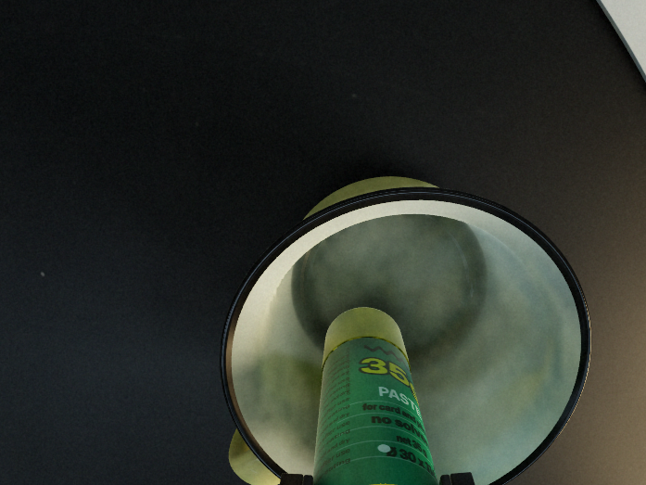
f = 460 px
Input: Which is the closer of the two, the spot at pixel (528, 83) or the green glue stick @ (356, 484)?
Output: It looks like the green glue stick @ (356, 484) is nearer.
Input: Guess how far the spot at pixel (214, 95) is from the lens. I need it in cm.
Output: About 17.9cm from the camera.
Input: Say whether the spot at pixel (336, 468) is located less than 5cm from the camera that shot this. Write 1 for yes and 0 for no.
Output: 0
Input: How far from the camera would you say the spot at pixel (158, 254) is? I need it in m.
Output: Close to 0.197m.
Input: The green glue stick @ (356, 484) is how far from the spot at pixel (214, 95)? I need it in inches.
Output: 6.0in
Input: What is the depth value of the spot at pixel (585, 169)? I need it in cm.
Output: I'd estimate 17.6cm.
